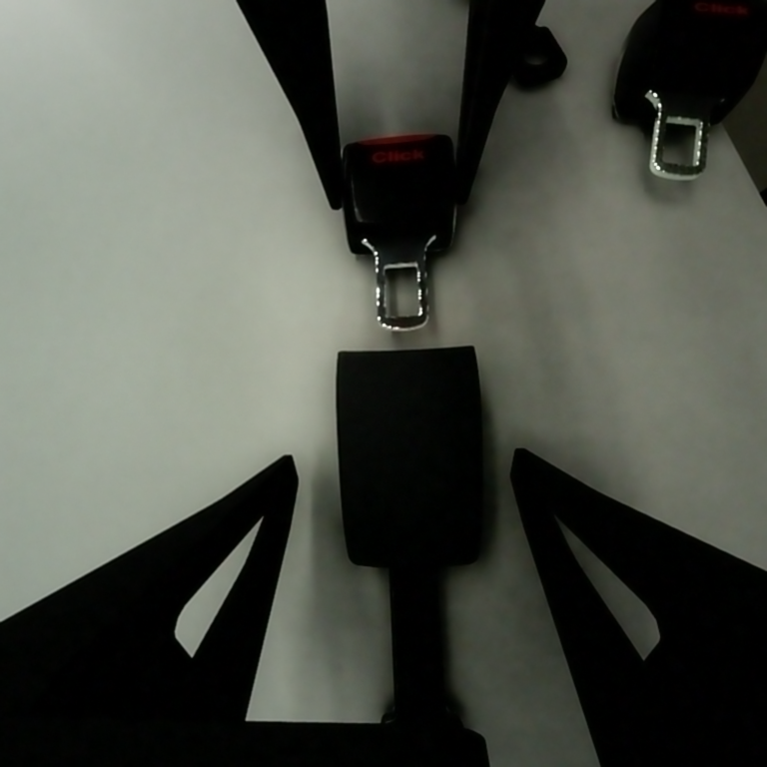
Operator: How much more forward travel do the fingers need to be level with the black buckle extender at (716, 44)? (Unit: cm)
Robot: about 10.2 centimeters
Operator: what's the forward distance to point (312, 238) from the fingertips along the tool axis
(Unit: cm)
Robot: about 8.6 centimeters
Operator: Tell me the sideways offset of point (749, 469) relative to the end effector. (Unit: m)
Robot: right by 0.137 meters
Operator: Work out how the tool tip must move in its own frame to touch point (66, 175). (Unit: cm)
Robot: left by 19.1 centimeters, then up by 10.0 centimeters, then forward by 12.1 centimeters
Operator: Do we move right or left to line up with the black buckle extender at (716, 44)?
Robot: right
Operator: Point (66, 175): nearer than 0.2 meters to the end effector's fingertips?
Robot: no
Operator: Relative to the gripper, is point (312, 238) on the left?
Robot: yes
